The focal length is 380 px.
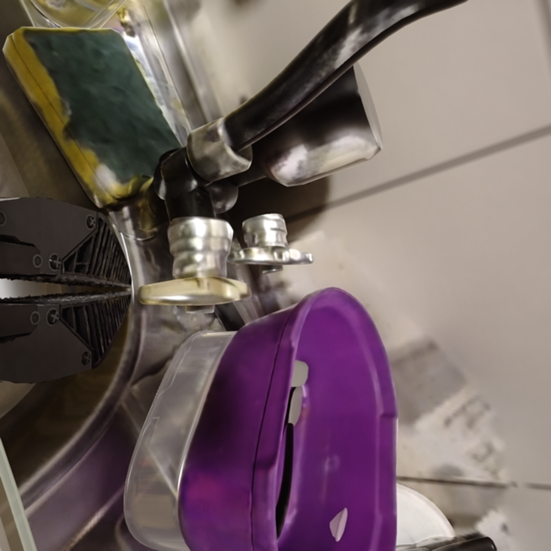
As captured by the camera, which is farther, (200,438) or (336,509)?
(336,509)

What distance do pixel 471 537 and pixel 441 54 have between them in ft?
1.35

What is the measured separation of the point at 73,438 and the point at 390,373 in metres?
0.22

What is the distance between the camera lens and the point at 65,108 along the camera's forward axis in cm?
23.4

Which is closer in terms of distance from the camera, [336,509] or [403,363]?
[336,509]

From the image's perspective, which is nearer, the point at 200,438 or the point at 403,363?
the point at 200,438

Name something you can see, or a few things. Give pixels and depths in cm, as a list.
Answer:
- black tap spout [353,26]: 13.1 cm
- metallic tap valve [187,288]: 19.0 cm

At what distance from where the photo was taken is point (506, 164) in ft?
0.82

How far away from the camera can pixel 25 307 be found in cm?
10.9

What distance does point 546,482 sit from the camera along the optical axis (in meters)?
0.31

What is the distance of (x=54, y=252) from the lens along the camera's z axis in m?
0.12

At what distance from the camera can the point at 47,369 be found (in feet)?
0.39

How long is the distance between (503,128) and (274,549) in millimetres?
265

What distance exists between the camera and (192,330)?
31.3 centimetres

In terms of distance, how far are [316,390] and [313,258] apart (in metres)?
0.12

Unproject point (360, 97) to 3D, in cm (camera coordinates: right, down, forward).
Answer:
(4.1, -8.6, 18.5)

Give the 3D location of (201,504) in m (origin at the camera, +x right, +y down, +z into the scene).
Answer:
(-0.038, 0.119, 0.199)

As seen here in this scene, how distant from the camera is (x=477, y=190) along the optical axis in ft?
0.86
